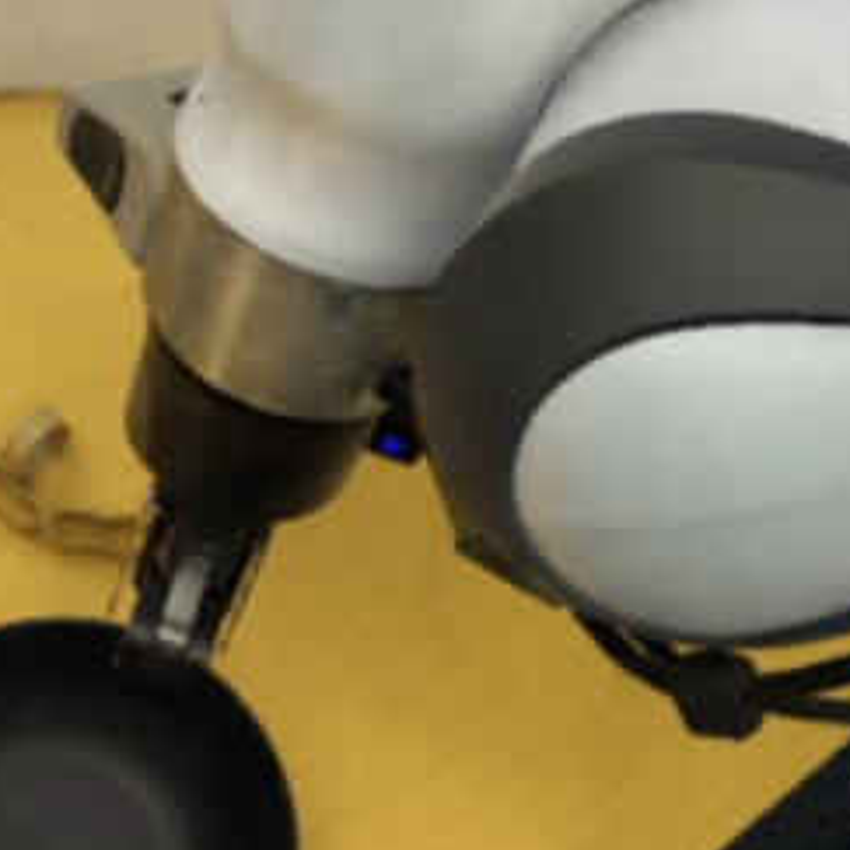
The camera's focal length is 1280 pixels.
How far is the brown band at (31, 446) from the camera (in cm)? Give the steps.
Physical size: about 3.2 cm
Edge pixels: (10, 468), (62, 416)
Apparent size = sqrt((62 - 10)^2 + (468 - 416)^2) = 74 px
Depth = focal length * physical size / apparent size = 1280 * 3.2 / 74 = 55.4 cm
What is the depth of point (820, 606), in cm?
20.9
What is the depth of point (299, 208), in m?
0.30
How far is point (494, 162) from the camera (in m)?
0.29
